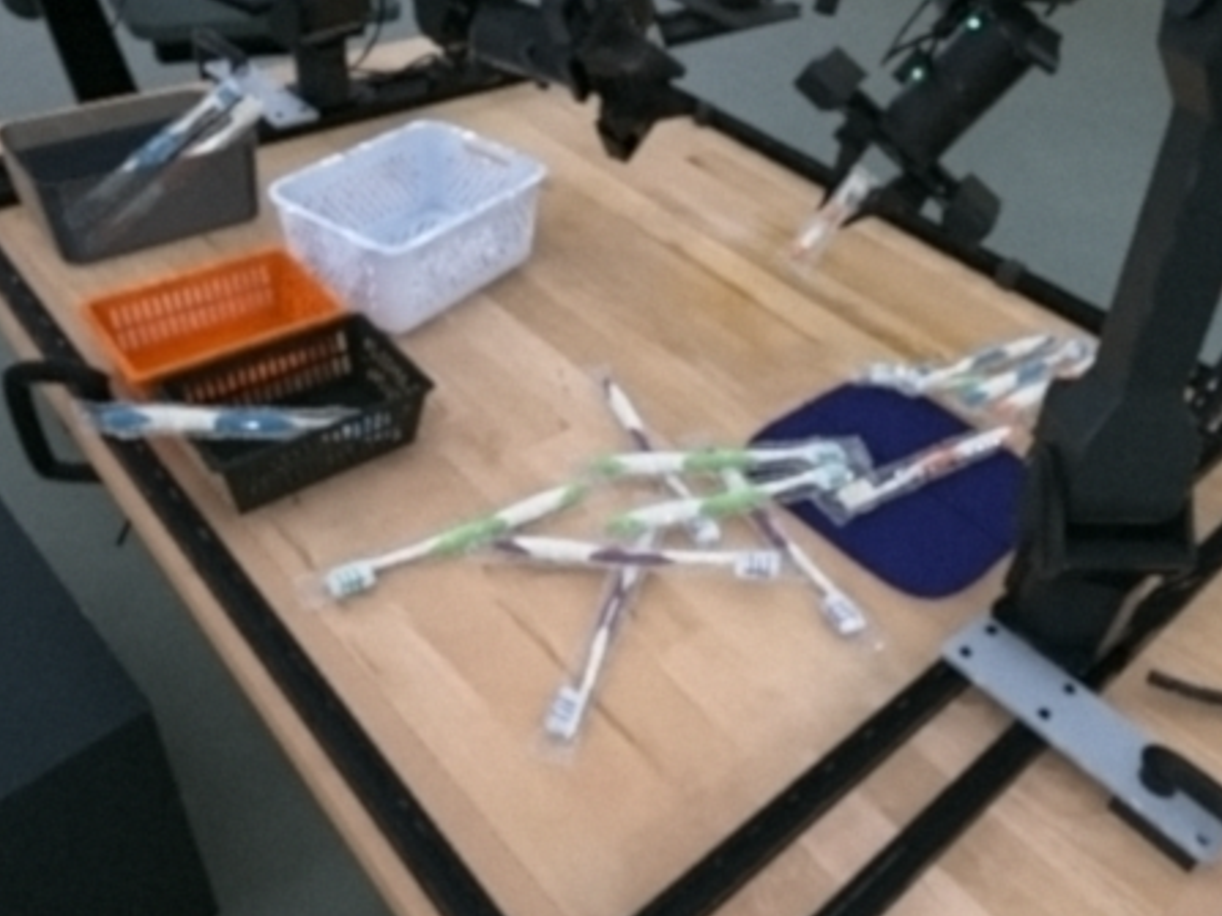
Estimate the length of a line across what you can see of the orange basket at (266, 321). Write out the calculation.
Actual span ≈ 16.0 cm
Edges: (112, 357), (301, 265)
Span in pixels = sqrt((301 - 112)^2 + (357 - 265)^2) = 210 px
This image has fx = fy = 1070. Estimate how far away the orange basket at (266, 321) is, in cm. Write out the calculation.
Depth = focal length * actual span / span in pixels = 1070 * 16.0 / 210 = 81.5 cm
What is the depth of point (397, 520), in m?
0.712
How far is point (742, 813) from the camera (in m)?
0.569
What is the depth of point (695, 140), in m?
1.214
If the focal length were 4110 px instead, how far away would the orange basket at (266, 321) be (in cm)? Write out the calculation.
Depth = focal length * actual span / span in pixels = 4110 * 16.0 / 210 = 313.1 cm
